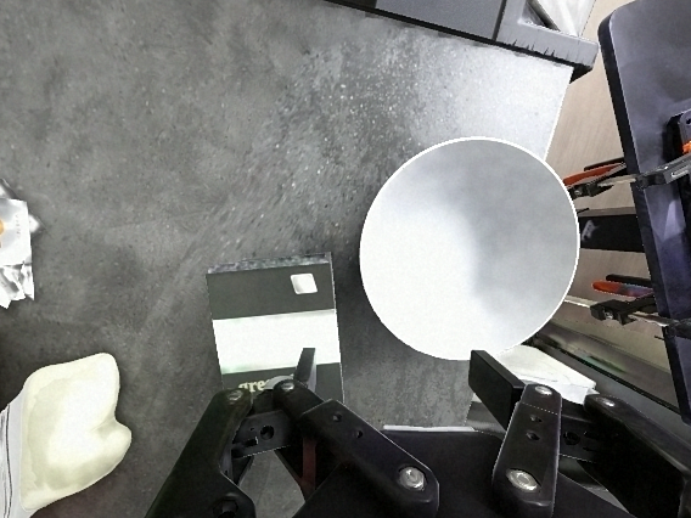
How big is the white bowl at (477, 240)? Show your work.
Actual span ≈ 17.4 cm
Opposite edges: (388, 329), (550, 168)
Span in pixels = sqrt((550 - 388)^2 + (329 - 168)^2) = 228 px
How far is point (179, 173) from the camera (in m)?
0.26
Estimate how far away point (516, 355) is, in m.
0.94
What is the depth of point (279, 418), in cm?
10.1
